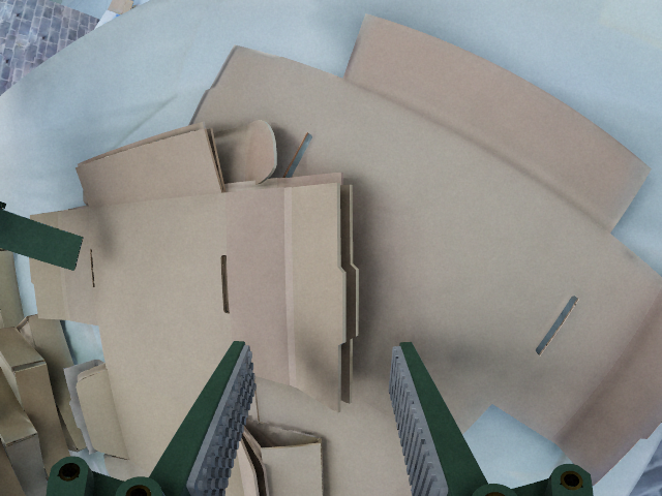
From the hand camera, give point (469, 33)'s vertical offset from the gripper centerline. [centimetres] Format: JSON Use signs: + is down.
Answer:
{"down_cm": -14.4}
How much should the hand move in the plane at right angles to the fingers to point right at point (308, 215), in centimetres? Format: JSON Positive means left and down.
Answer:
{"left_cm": 0.6, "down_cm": -5.6}
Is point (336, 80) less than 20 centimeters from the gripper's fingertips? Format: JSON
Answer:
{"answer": true}
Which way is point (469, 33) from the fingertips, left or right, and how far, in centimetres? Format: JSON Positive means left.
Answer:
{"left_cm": -6.9}
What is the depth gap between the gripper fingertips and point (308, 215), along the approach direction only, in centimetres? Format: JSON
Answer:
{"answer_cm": 2.5}
